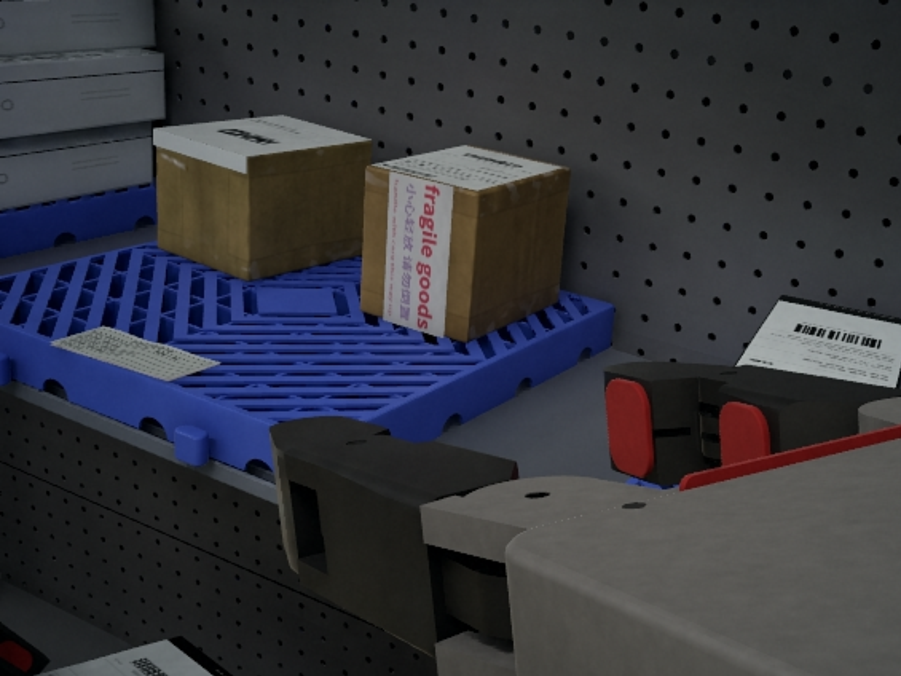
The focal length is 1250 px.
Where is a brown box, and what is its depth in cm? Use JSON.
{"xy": [463, 252], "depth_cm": 72.4}
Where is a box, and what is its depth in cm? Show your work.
Position in the image: (137, 90)
Opposite edges: (79, 76), (84, 129)
Span in the image = sqrt((84 - 79)^2 + (129 - 76)^2) = 53 px
True span: about 3.8 cm
Depth = focal length * true span / span in the image = 1250 * 3.8 / 53 = 89.6 cm
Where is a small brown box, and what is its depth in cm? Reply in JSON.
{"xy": [236, 222], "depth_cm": 79.2}
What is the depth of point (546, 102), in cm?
82.6
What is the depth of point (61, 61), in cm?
88.9
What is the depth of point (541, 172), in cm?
77.2
